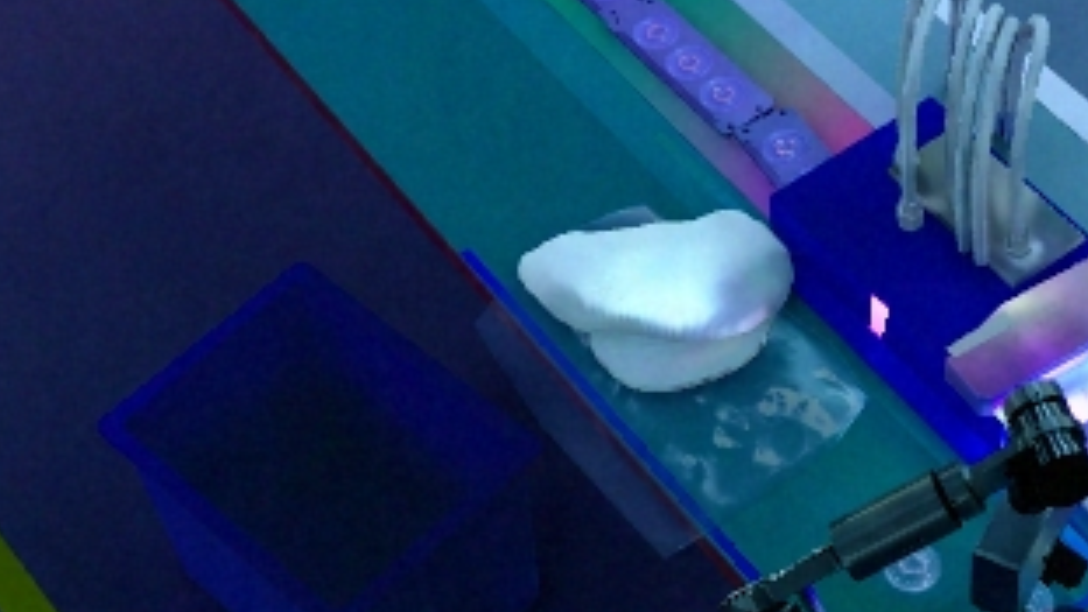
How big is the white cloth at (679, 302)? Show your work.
Real size: about 23.8 cm
Opposite edges: (560, 320), (789, 287)
Size in pixels = sqrt((789 - 560)^2 + (320 - 287)^2) = 231 px
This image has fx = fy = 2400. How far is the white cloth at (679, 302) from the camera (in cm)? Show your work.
Depth = focal length * real size / size in pixels = 2400 * 23.8 / 231 = 247.3 cm
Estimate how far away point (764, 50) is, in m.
2.73
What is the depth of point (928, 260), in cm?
243.1
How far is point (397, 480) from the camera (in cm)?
323.1
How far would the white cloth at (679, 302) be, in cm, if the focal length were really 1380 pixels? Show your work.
Depth = focal length * real size / size in pixels = 1380 * 23.8 / 231 = 142.2 cm
